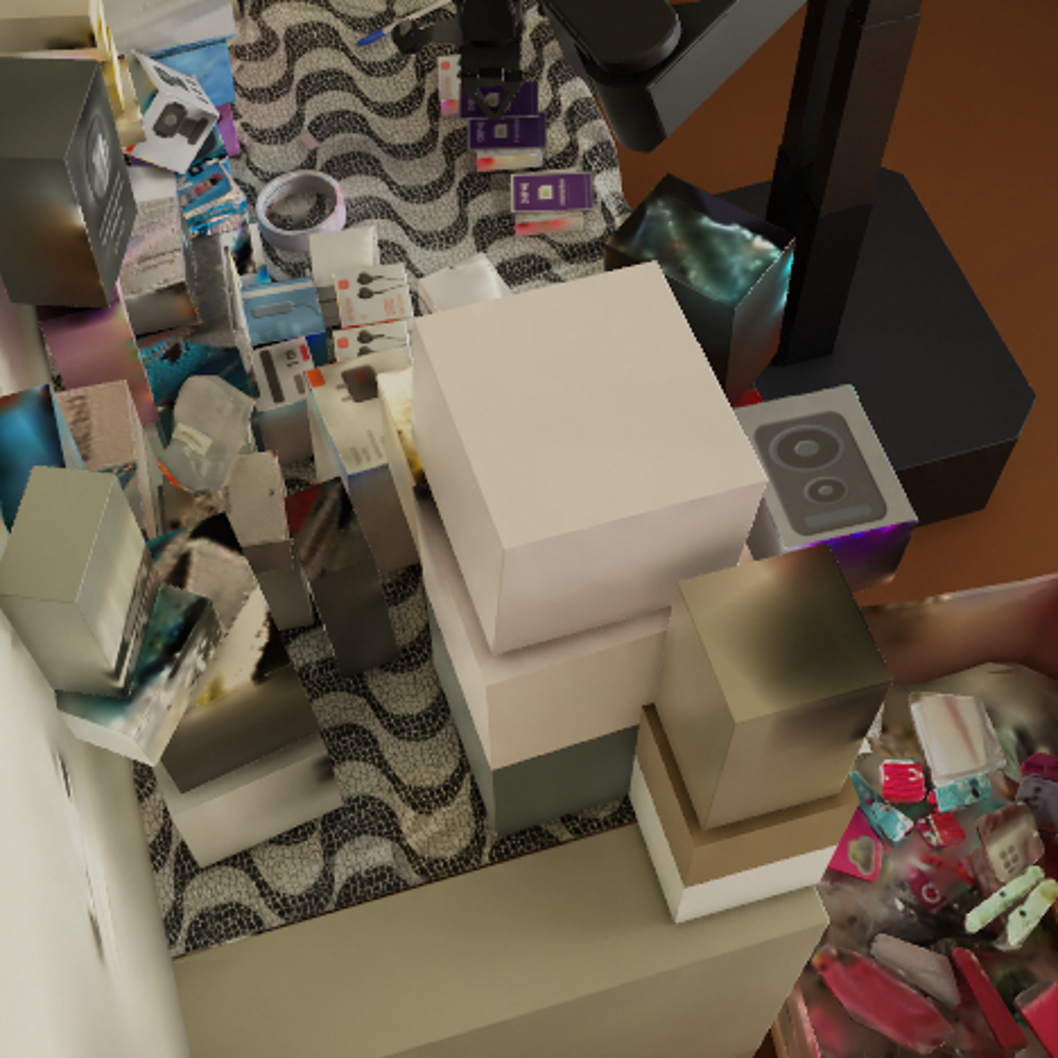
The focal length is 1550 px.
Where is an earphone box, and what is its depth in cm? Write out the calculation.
Location: (369, 285)
Edge pixels: (339, 307), (409, 295)
Size in the image = sqrt((409 - 339)^2 + (307 - 295)^2) = 71 px
Physical size: about 7.3 cm
Distance = focal length * physical size / size in the image = 1550 * 7.3 / 71 = 159.4 cm
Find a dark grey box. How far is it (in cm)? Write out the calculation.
Location: (50, 139)
Edge pixels: (14, 57), (79, 307)
Size in the image = sqrt((79 - 14)^2 + (307 - 57)^2) = 258 px
Physical size: about 21.0 cm
Distance = focal length * physical size / size in the image = 1550 * 21.0 / 258 = 126.2 cm
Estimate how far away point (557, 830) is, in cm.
139.7
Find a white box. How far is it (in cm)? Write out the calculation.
Location: (638, 482)
Edge pixels: (526, 292), (646, 612)
Size in the image = sqrt((646 - 526)^2 + (612 - 292)^2) = 342 px
Physical size: about 24.6 cm
Distance = focal length * physical size / size in the image = 1550 * 24.6 / 342 = 111.5 cm
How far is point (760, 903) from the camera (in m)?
1.350
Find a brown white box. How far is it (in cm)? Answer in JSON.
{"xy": [778, 835], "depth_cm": 120.3}
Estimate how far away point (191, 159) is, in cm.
170.3
